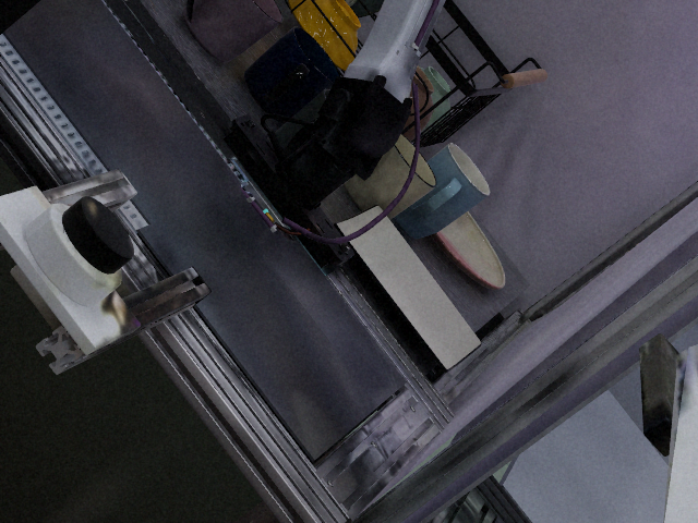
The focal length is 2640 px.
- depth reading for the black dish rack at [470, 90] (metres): 3.37
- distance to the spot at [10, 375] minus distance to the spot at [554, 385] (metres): 1.40
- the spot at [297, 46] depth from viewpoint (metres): 3.11
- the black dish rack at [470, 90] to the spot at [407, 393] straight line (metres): 0.61
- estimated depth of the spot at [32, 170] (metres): 2.44
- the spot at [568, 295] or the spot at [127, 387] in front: spot at [568, 295]
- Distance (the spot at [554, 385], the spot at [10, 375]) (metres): 1.58
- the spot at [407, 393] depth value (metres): 2.89
